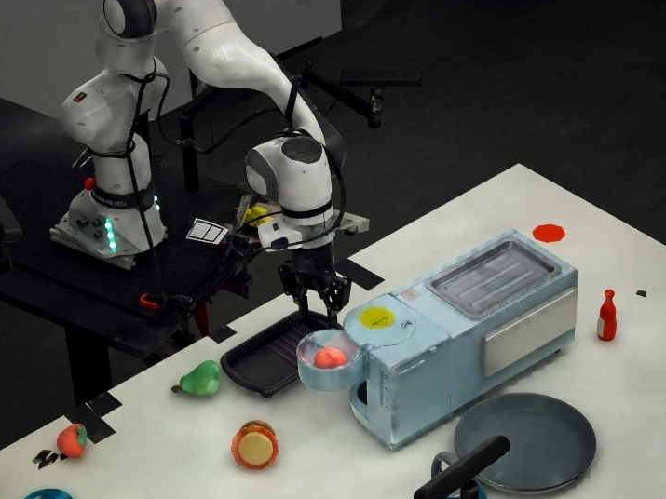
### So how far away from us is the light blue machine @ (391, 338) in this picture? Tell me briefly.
It's 3.08 m away.

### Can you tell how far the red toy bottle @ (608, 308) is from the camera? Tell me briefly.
3.33 m or so.

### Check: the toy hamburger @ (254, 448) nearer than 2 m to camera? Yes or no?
no

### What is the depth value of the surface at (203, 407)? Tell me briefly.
Approximately 3.25 m.

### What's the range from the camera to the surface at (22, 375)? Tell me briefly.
Close to 4.51 m.

